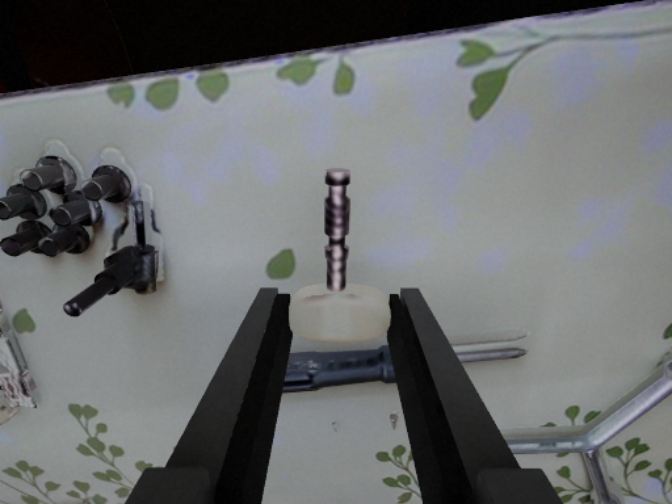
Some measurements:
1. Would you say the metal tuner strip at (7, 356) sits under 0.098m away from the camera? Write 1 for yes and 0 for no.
0
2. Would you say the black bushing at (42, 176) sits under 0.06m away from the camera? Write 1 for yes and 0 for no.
0
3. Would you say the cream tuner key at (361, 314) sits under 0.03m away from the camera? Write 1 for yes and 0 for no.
0
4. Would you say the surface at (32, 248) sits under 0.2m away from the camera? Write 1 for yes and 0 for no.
1
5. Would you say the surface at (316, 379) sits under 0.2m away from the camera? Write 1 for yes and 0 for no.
1
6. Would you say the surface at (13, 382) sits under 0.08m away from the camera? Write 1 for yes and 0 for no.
0
